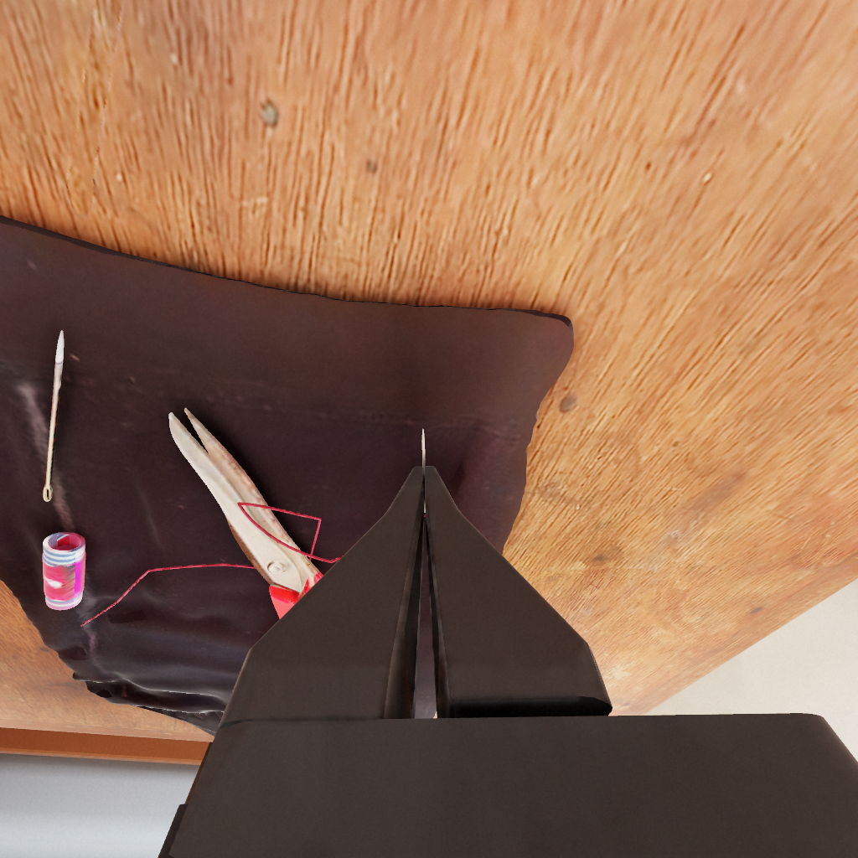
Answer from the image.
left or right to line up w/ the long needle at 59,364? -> Left
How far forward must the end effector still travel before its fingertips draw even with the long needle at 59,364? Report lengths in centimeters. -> Approx. 1.1 cm
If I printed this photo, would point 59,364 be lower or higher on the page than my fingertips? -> Higher
